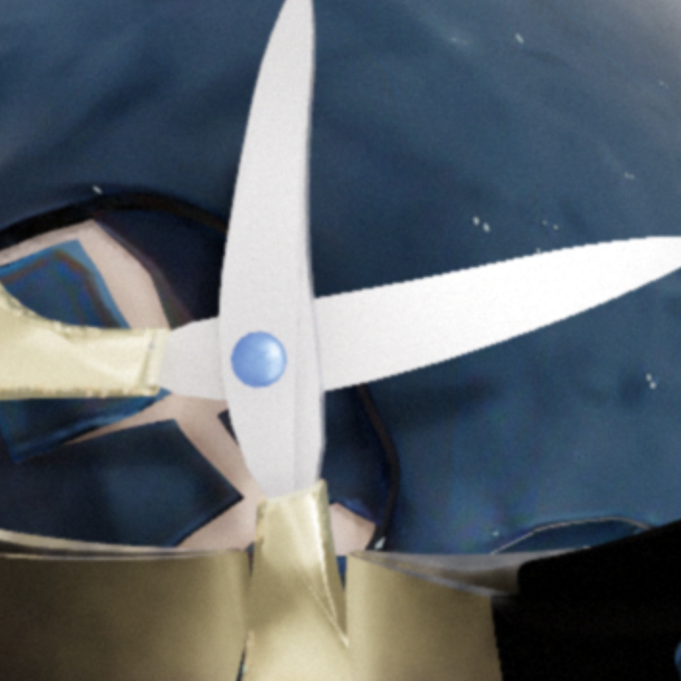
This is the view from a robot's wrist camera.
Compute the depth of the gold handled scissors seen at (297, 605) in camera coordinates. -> 6.8cm
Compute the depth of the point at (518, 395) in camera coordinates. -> 14.2cm
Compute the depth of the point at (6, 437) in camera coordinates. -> 12.3cm
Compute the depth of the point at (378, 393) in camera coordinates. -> 13.5cm
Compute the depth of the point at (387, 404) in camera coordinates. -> 13.5cm
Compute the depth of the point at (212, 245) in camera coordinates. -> 14.6cm
